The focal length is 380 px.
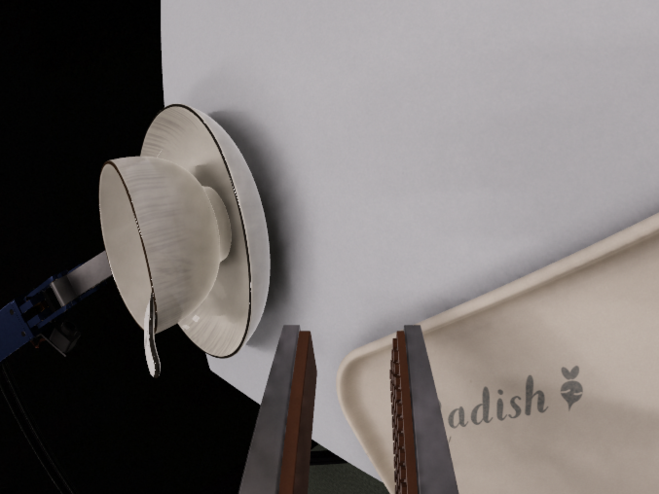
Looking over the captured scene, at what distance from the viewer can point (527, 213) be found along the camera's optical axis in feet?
0.394

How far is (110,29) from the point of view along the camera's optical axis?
1.012m

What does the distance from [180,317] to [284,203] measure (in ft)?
0.301

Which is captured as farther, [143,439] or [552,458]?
[143,439]

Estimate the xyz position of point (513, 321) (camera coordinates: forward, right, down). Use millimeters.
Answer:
(128, 69, 27)

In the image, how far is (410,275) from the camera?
164 millimetres

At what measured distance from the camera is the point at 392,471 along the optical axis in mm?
193

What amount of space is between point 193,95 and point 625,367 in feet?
1.019

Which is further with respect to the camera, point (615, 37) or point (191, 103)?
point (191, 103)

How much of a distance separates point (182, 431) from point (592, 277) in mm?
1700

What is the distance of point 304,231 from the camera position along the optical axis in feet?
0.685

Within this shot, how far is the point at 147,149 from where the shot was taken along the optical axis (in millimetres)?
273

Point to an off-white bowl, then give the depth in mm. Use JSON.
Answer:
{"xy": [154, 217], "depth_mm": 181}

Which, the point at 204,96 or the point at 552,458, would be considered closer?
the point at 552,458

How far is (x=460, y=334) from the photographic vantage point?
0.479ft

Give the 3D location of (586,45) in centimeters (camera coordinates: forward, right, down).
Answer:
(9.0, 7.9, -6.8)

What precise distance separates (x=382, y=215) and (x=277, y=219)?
0.077 metres

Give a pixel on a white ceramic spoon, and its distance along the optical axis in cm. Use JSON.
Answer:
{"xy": [149, 350], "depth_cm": 17.8}

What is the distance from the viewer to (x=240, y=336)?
24.6 cm
